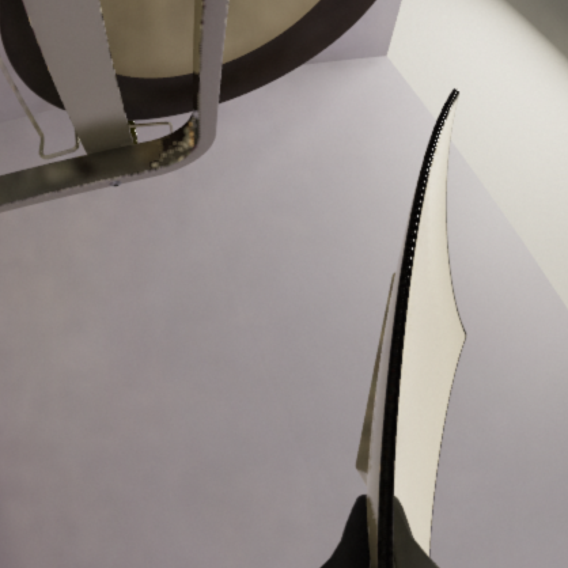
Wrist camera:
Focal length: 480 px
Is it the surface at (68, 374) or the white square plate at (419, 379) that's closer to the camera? The white square plate at (419, 379).
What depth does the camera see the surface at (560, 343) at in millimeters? Roughly 579 mm.
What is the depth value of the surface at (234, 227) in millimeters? Roughly 660 mm.
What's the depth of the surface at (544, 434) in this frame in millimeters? Roughly 517 mm.
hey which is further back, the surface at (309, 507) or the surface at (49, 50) The surface at (309, 507).
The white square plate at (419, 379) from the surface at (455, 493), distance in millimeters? Roughly 306 mm.
